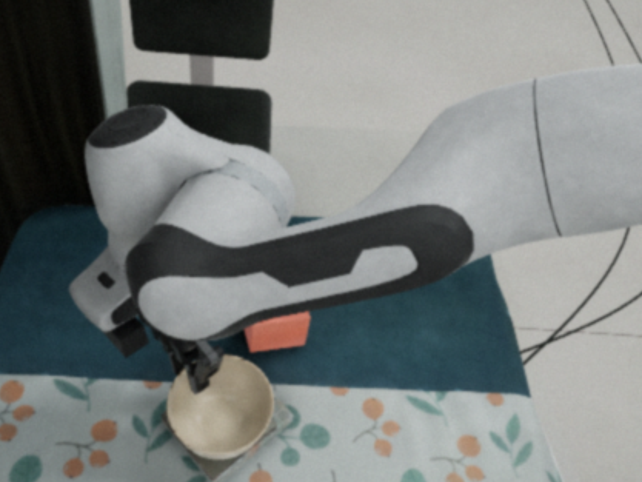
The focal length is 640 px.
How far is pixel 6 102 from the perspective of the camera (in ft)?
2.756

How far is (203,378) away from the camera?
2.249 ft

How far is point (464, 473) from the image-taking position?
2.601 ft

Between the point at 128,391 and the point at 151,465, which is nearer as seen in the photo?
the point at 151,465

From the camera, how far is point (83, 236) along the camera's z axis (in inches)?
36.86

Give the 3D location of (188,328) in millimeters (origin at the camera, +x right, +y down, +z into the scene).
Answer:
(-97, 63, 472)

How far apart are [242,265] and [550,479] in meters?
0.554

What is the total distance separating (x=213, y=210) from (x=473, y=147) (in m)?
0.195

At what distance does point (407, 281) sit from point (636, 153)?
0.156 metres

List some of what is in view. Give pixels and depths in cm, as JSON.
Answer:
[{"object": "beige bowl", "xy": [224, 407], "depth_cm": 77.7}]

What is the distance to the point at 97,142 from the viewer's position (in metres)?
0.518

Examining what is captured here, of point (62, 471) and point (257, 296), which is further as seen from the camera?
point (62, 471)

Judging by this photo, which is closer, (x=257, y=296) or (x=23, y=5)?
(x=257, y=296)

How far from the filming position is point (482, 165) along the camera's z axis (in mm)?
408

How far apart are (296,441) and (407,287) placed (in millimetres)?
418

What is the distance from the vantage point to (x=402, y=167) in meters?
0.431

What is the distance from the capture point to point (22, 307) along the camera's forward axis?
851 mm

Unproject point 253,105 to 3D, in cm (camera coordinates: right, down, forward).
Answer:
(-16.7, -33.4, 156.2)
